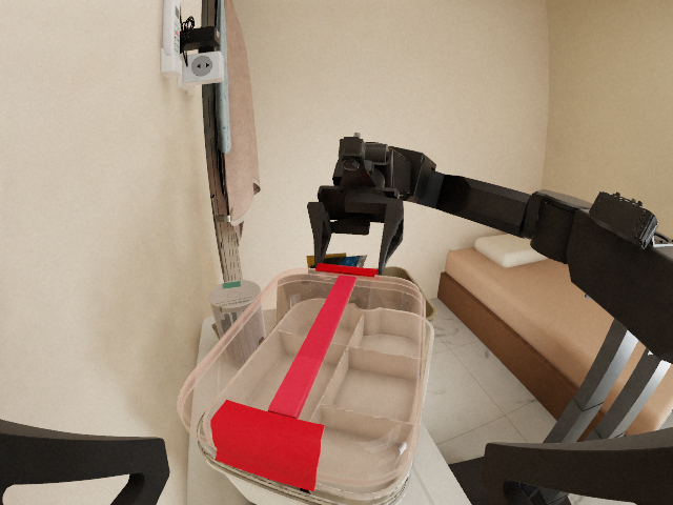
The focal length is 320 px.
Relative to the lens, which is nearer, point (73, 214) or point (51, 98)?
point (51, 98)

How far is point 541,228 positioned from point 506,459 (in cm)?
53.7

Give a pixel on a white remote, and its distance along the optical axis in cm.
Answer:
(168, 36), 35.0 cm

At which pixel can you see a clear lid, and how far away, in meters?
(360, 400), 0.192 meters

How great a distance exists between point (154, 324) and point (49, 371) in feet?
0.662

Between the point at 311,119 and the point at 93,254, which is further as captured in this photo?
the point at 311,119

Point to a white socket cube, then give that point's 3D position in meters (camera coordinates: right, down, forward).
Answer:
[202,74], at (-0.246, -0.327, 0.486)

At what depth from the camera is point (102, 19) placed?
0.173 meters

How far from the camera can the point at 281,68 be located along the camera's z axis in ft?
5.203

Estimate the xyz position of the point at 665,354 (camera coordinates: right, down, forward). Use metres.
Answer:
(0.388, 0.120, 0.218)

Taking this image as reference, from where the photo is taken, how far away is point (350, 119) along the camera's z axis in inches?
71.12

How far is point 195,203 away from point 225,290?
29.2cm

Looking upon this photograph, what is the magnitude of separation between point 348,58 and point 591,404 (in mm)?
1945

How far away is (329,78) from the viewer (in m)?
1.676

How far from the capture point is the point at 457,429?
1.352 meters

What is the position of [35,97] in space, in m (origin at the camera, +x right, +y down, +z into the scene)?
(-0.179, -0.092, 0.112)

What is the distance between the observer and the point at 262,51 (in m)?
1.515

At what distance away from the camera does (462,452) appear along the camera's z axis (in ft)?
4.007

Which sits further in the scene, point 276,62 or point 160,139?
point 276,62

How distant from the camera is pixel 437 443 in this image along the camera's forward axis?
1.292 m
